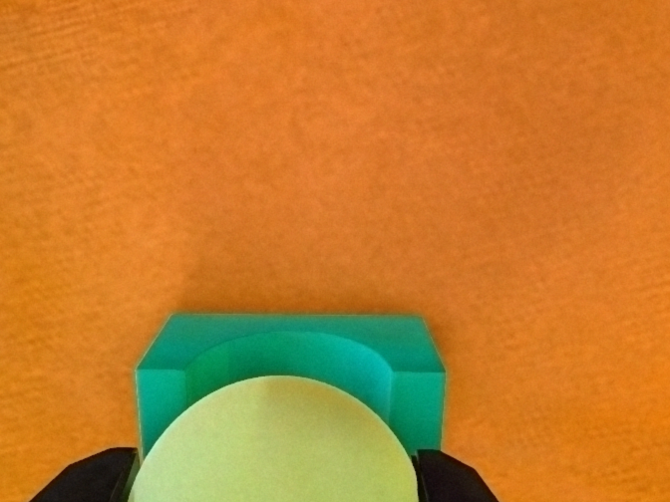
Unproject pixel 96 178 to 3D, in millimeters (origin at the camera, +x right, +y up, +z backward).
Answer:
(-55, 17, -132)

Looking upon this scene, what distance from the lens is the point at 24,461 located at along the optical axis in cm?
15.1

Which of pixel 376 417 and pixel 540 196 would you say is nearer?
pixel 376 417

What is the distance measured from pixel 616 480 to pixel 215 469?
11.7 cm

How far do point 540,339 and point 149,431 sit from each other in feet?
0.306

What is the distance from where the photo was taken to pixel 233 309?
14.1 cm

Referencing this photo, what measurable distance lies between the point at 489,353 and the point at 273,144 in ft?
0.239

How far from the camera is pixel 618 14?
12.4 cm

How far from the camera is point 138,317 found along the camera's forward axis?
0.463 ft

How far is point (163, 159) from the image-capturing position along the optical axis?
131 millimetres

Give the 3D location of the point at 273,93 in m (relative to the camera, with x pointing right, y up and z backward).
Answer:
(-0.013, 0.035, -0.127)

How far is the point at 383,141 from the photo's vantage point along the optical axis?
0.429 ft

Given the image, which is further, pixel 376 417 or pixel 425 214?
pixel 425 214

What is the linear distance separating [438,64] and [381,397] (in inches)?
2.84

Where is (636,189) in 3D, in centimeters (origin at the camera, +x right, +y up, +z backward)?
(6.9, 1.4, -13.5)

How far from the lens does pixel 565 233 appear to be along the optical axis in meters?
0.137

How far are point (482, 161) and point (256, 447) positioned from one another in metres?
0.082

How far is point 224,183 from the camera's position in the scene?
0.435 feet

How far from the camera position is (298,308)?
141 mm

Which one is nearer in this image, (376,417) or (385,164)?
(376,417)
